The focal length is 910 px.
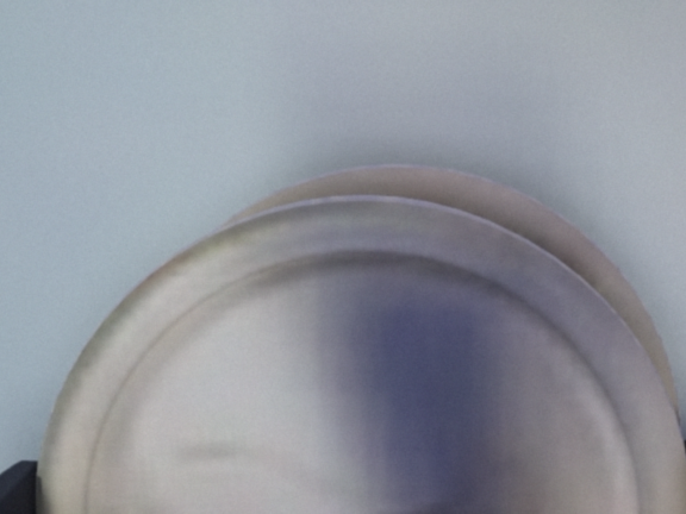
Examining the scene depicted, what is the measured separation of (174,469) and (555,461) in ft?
0.148

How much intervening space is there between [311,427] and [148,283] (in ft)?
0.083

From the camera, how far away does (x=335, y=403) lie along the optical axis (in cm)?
10.7

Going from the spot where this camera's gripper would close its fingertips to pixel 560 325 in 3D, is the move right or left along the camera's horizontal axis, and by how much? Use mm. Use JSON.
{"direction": "right", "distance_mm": 23}

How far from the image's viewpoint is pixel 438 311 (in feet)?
0.346

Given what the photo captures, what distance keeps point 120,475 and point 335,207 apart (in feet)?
0.134

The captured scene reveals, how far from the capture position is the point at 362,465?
108mm

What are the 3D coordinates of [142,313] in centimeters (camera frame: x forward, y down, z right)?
(10.6, 0.7, -2.3)

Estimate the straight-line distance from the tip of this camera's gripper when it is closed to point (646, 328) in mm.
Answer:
44

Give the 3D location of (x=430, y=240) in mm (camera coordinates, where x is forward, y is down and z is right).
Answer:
(104, -2, 10)

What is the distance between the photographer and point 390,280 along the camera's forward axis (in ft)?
0.345

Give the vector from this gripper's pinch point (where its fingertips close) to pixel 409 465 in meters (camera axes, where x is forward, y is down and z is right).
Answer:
(-0.006, -0.004, 0.005)

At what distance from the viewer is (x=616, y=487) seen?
0.107 meters

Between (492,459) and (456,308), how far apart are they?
0.061 feet

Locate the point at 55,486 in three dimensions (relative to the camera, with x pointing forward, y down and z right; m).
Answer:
(0.108, 0.027, -0.034)

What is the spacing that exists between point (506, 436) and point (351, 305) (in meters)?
0.024

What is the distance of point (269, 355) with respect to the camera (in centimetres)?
10.7

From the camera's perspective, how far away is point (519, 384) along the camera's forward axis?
10.6 cm

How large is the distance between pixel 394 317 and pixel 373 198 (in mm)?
14

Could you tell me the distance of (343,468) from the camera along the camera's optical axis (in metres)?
0.108

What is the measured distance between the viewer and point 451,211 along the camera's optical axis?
10.4cm
